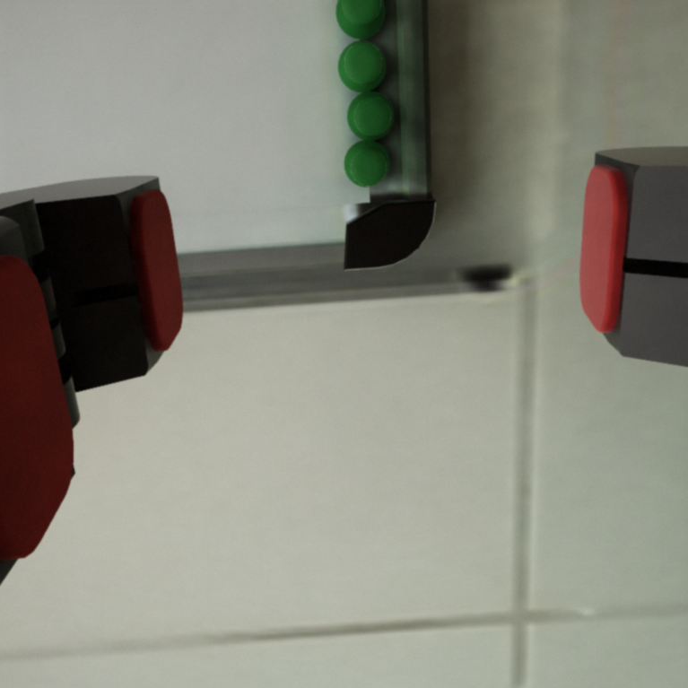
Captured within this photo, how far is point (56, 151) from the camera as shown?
223mm

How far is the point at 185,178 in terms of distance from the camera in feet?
0.74

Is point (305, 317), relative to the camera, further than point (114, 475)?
No

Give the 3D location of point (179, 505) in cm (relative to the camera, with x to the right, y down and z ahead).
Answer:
(-7.4, 7.3, 29.3)

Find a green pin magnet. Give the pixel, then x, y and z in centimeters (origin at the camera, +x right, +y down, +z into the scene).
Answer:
(370, 157), at (0.8, -5.8, 20.3)

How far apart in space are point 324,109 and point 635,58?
113 mm

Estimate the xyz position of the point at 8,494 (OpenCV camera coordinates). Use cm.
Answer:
(-3.8, 1.7, 7.3)

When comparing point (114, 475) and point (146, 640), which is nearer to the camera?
point (114, 475)

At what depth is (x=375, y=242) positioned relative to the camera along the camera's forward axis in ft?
0.74

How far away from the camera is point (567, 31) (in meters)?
0.23

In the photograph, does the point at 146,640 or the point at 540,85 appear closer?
the point at 540,85

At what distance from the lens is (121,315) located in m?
0.13

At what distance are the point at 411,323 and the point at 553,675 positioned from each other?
0.20 meters

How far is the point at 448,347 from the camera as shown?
0.27m

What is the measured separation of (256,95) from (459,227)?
0.295ft

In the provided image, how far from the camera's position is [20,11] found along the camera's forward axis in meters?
0.21

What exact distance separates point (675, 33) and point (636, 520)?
0.658ft

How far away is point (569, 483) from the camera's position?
0.947 ft
